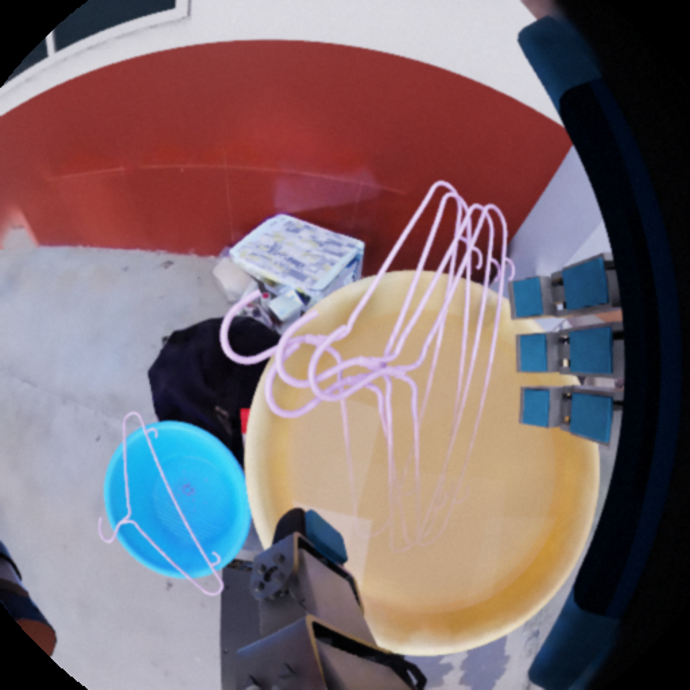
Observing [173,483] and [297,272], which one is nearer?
[173,483]

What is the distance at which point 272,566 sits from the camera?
0.071 m

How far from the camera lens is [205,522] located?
600 millimetres

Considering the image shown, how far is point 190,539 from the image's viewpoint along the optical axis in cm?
56.6

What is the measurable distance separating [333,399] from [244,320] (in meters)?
0.710

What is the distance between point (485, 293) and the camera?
0.326 meters

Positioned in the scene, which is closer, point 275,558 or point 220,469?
point 275,558

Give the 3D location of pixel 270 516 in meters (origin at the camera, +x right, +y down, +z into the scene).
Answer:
(-0.053, 0.121, 0.181)

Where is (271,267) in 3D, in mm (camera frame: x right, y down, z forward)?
(-279, -295, 1078)

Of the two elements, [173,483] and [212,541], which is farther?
[173,483]

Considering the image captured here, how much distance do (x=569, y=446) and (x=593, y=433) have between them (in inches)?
9.85

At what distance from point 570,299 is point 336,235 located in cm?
118.5

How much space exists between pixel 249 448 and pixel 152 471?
0.653m

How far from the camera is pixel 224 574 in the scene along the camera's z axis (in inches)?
22.39

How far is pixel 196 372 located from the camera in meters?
0.709

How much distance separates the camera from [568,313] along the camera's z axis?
132 mm

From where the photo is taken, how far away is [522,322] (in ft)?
1.082

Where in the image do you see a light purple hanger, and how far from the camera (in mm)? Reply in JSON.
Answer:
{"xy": [398, 369], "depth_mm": 256}
